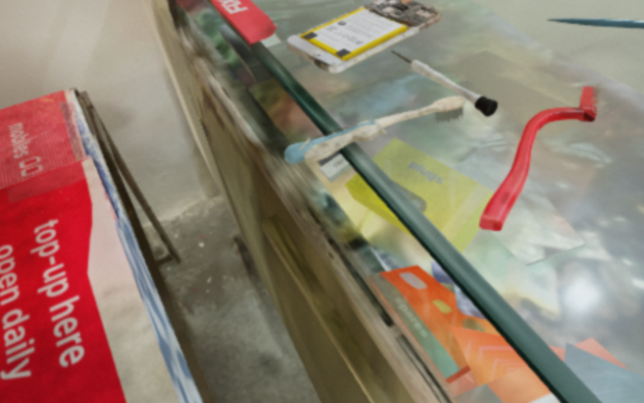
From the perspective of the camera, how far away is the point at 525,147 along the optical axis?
1.090 ft

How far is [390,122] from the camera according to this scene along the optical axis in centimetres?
36.6

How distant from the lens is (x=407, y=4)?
515mm

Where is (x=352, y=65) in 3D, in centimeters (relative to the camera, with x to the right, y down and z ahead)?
(2.9, -12.8, 44.6)

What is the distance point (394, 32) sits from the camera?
0.469m

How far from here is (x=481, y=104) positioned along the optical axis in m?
0.376

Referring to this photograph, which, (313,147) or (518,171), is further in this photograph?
(313,147)

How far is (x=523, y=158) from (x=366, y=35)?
0.217m

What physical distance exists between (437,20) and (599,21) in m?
0.158

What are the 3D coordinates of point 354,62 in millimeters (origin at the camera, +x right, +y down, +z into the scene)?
(30, -130, 446)

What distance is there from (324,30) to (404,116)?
0.553 ft

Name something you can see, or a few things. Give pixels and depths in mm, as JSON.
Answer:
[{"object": "open white phone", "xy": [387, 28], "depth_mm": 475}, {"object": "toothbrush", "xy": [453, 111], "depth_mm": 373}, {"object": "red wire brush", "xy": [503, 200], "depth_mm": 302}]

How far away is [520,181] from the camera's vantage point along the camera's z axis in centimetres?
31.3

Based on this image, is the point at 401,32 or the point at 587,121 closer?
the point at 587,121

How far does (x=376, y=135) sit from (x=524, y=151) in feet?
0.349

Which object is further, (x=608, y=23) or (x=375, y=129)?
(x=608, y=23)

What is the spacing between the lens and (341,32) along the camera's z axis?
0.475 metres

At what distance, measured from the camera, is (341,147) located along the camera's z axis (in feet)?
1.182
